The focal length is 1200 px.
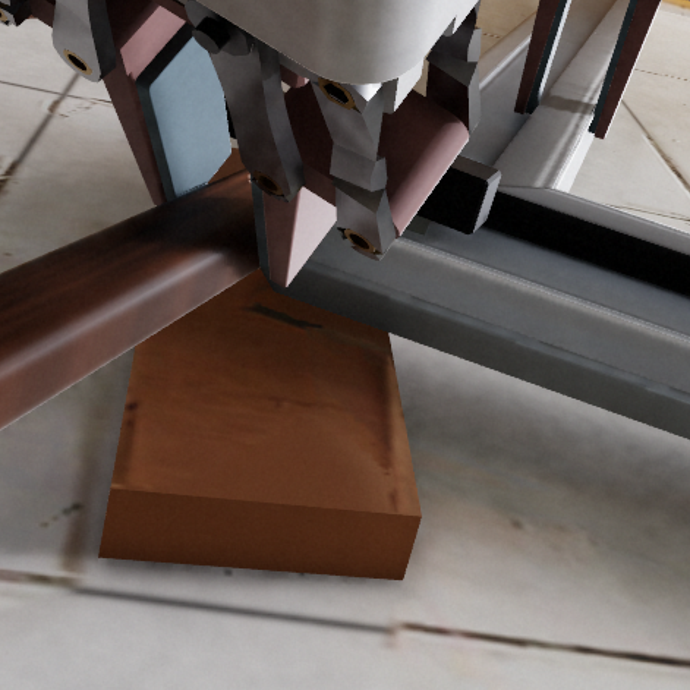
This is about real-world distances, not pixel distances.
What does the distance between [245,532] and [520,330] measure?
96 millimetres

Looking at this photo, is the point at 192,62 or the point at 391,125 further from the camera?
the point at 192,62

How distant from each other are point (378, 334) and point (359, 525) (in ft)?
0.28

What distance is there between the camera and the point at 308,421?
0.29 m

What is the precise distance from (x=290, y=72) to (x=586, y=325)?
17.0 cm

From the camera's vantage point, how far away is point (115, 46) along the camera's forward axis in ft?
0.66

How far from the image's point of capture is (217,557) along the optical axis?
267 millimetres

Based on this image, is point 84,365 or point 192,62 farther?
point 192,62

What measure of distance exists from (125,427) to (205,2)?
14.7 cm

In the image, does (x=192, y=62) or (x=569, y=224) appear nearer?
(x=192, y=62)

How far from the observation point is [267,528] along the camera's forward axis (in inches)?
10.43

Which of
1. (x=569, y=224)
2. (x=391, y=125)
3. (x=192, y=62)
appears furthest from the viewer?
(x=569, y=224)

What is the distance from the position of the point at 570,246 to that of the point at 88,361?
0.19 metres

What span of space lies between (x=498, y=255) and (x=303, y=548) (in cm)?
11.4

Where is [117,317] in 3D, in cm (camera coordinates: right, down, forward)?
(-3.8, -0.5, 20.7)

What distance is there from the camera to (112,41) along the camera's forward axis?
0.652ft

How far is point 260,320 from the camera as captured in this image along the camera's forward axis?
33.2 centimetres

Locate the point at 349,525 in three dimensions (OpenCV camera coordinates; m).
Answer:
(0.001, 0.039, 0.267)

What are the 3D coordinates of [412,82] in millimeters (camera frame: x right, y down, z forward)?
(9, -36, 160)

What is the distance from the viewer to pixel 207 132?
0.25 meters

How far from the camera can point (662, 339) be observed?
32.0 cm

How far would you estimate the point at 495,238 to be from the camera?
354 millimetres

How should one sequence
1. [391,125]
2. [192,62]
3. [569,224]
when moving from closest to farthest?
[391,125], [192,62], [569,224]
